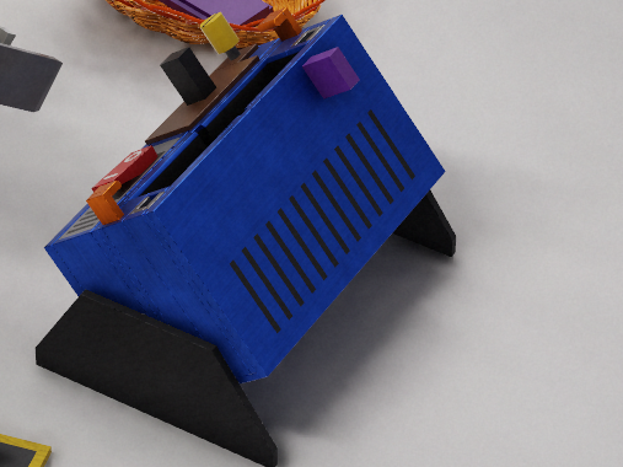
> If you measured from the camera, would the blue box near (160, 333) or the orange basket near (164, 17) be closer?
the blue box
> Compute the depth of the brown panel near (183, 76) in camera coordinates. I need it in cm.
175 cm
> Estimate how far the orange basket near (164, 17) lies from the spot at pixel (617, 457) in the physical scene. I need it in cm.
42 cm
> For this image, determine the depth of the spot at pixel (49, 223). I need it in cm.
184 cm
> What distance separates the spot at pixel (617, 457) from the camera (cm)?
171 cm
